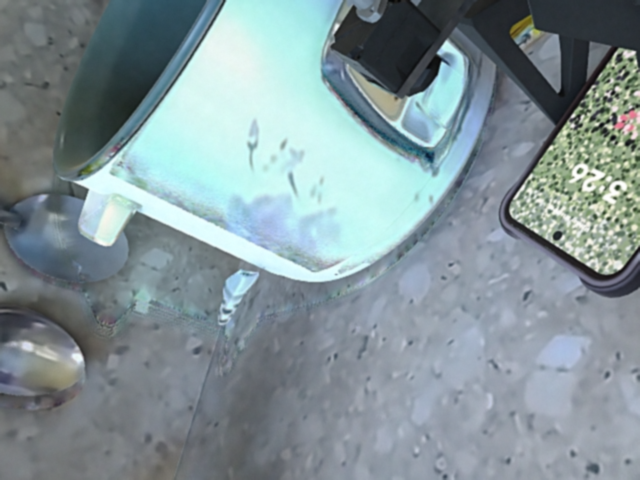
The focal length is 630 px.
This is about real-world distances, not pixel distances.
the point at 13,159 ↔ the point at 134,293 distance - 14.0 cm
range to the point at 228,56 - 29.7 cm
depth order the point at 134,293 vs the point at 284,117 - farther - The point at 134,293
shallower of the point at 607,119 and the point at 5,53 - The point at 607,119
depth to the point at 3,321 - 45.8 cm
